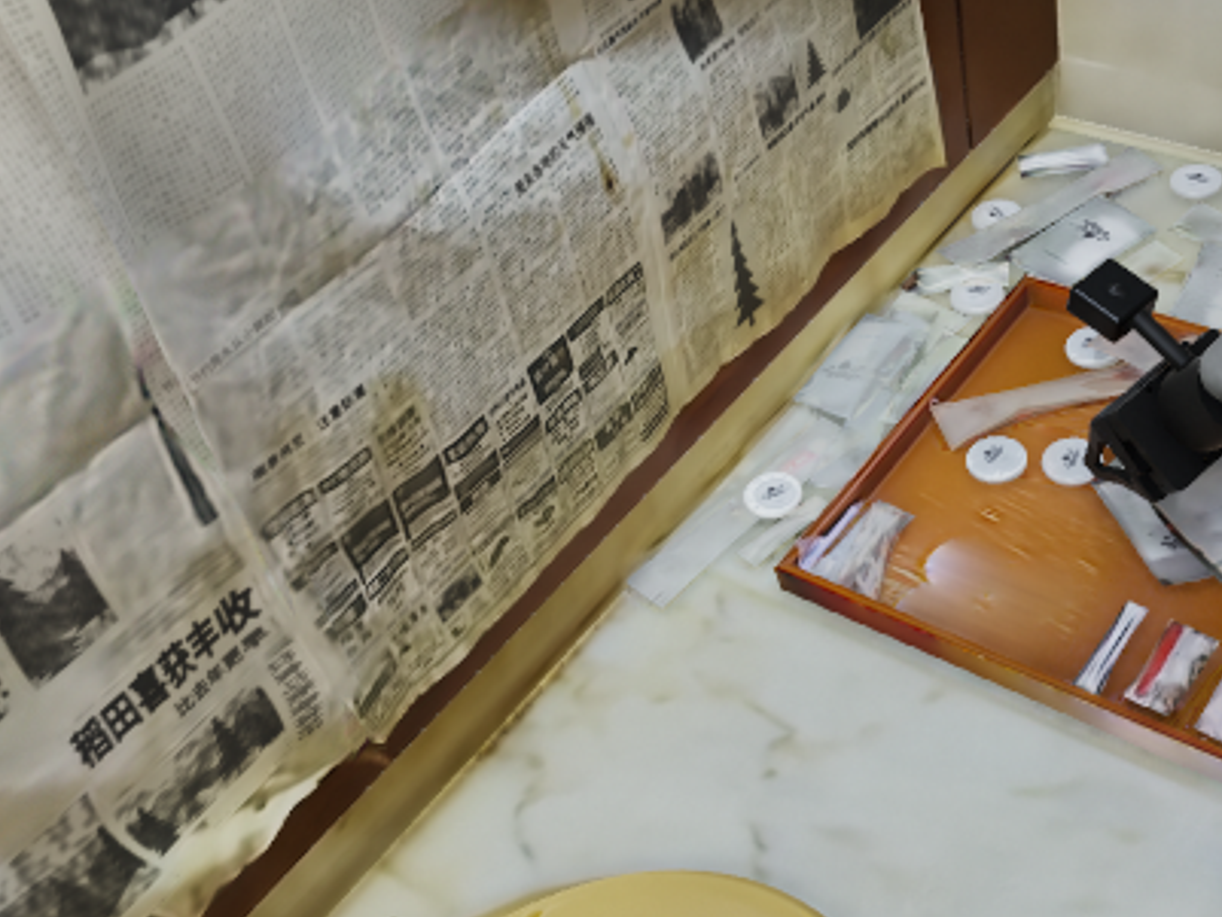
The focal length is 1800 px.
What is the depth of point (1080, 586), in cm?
120.1
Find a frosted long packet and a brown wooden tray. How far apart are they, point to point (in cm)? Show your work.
Frosted long packet: at (988, 418), depth ≈ 132.3 cm
Brown wooden tray: at (961, 568), depth ≈ 123.2 cm
Offset across the image ≈ 10.5 cm
Depth offset = 132.3 − 123.2 = 9.1 cm
Total distance = √(offset across the image² + depth offset²) = √(10.5² + 9.1²) = 13.9 cm
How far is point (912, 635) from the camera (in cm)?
118.1
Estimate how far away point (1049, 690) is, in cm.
112.1
